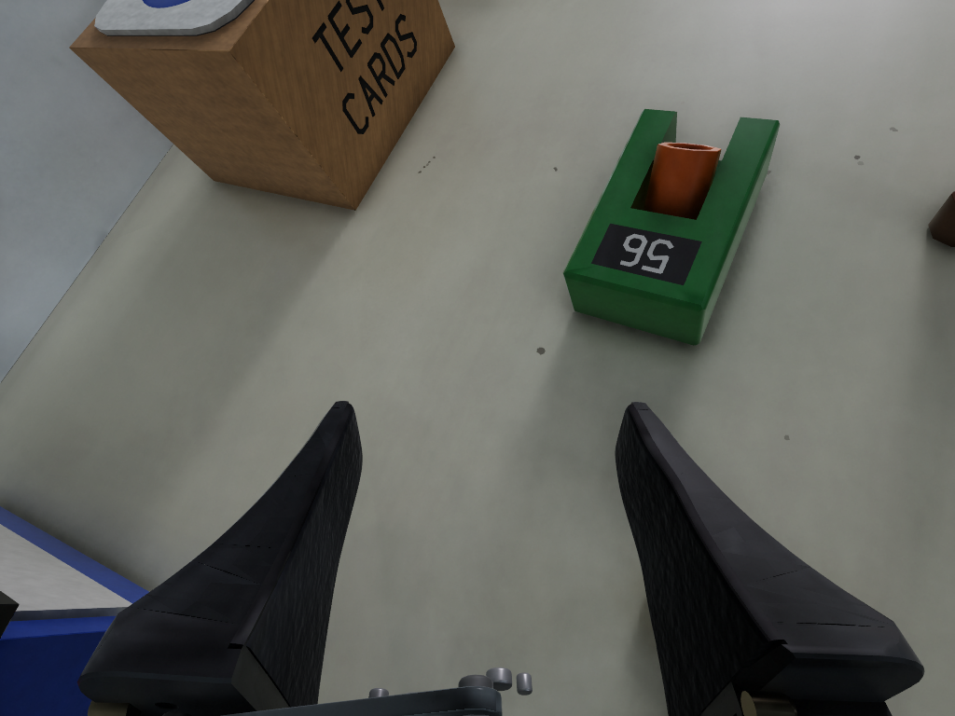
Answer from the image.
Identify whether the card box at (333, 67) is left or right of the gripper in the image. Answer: Confirmed: left.
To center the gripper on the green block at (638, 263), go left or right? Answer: Pretty sure it's right.
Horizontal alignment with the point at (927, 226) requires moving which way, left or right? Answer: The answer is right.
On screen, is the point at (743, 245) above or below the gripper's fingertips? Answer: In the image, the point at (743, 245) is above the gripper's fingertips.
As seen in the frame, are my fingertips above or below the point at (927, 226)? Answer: The fingertips appear below the point at (927, 226) in the frame.
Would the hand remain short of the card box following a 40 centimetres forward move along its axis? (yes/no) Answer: no
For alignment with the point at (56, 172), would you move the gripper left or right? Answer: left
